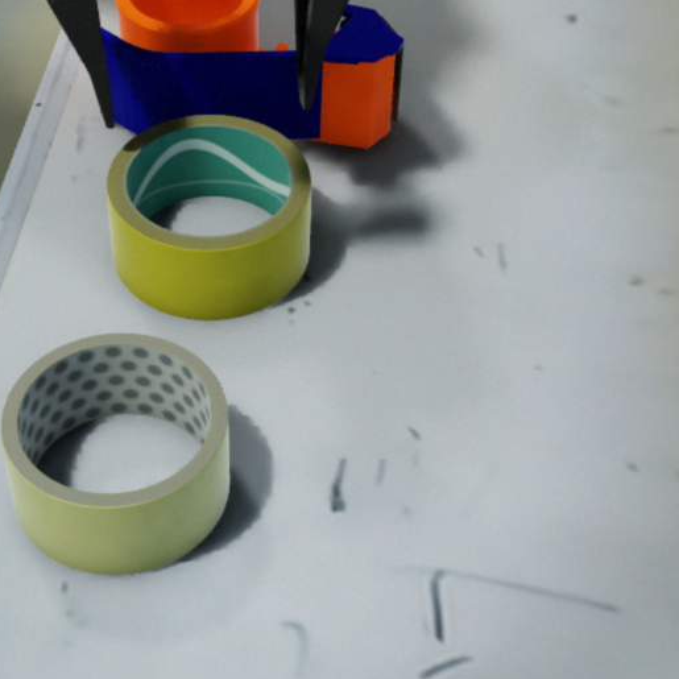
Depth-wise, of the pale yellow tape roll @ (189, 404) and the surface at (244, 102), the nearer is the pale yellow tape roll @ (189, 404).
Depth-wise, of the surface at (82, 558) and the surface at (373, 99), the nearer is the surface at (82, 558).
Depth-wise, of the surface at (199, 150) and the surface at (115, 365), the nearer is the surface at (115, 365).
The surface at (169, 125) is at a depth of 729 millimeters.
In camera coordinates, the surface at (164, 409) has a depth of 660 millimeters.
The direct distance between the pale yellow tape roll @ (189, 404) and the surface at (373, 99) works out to 209 millimeters.
